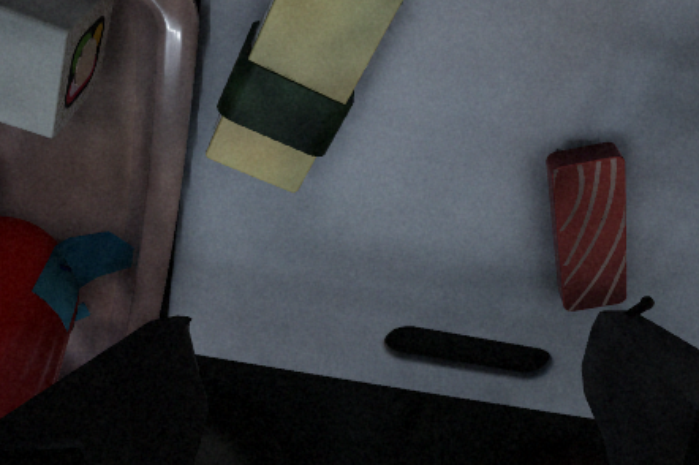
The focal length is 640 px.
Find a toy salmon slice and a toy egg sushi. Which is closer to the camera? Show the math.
Toy salmon slice: pixel (585, 220), depth ≈ 24.4 cm
Toy egg sushi: pixel (282, 116), depth ≈ 19.0 cm
Depths: 19.0 < 24.4
Closer: toy egg sushi
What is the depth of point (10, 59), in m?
0.178
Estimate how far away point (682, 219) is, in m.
0.261
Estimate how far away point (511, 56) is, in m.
0.219
